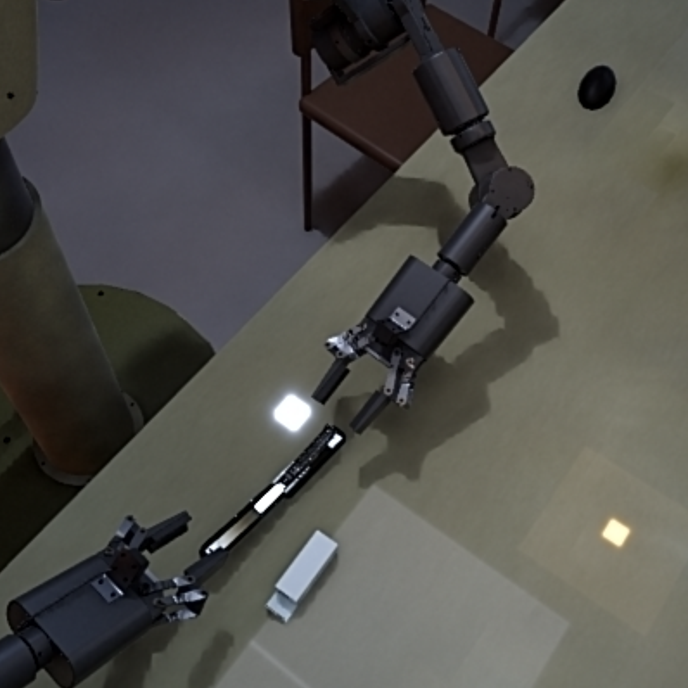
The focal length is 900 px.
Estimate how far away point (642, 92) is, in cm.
147.3
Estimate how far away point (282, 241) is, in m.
2.25
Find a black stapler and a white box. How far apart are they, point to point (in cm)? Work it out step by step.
Black stapler: at (315, 458), depth: about 109.7 cm
White box: at (312, 555), depth: about 101.9 cm
Gap across the image: about 9.5 cm
Depth gap = 109.7 - 101.9 = 7.8 cm
Distance = sqrt(gap across the image^2 + depth gap^2) = sqrt(9.5^2 + 7.8^2) = 12.3 cm
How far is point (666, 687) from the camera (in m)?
0.96
